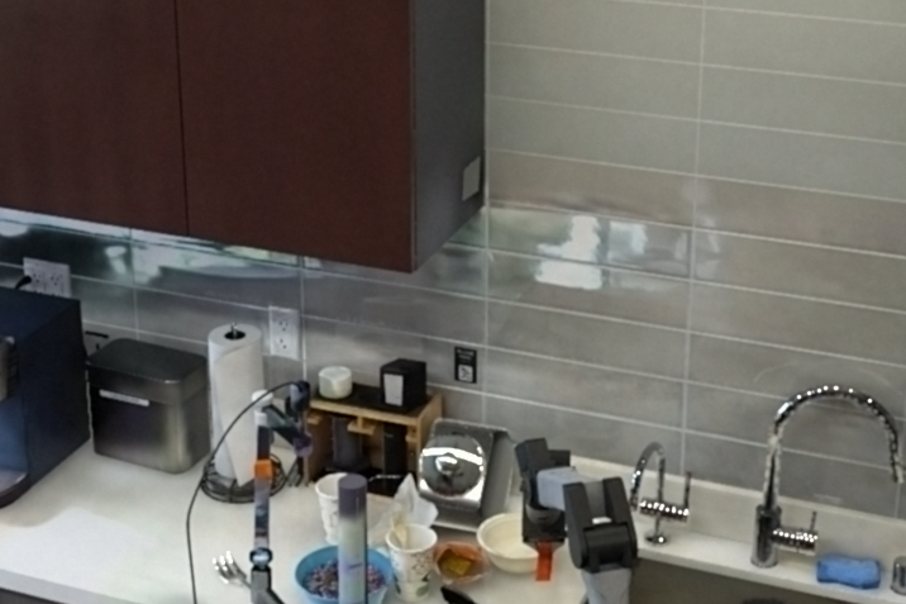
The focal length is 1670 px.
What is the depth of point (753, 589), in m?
3.084
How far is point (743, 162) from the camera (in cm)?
295.1
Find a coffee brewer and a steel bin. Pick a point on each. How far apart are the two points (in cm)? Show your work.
Coffee brewer: pixel (22, 343), depth ≈ 326.3 cm
Steel bin: pixel (138, 428), depth ≈ 340.0 cm
Gap in the image plane ≈ 27.7 cm
Depth gap = 340.0 - 326.3 = 13.7 cm
Straight-line distance = √(gap in the image plane² + depth gap²) = √(27.7² + 13.7²) = 30.9 cm
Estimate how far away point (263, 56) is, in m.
2.840
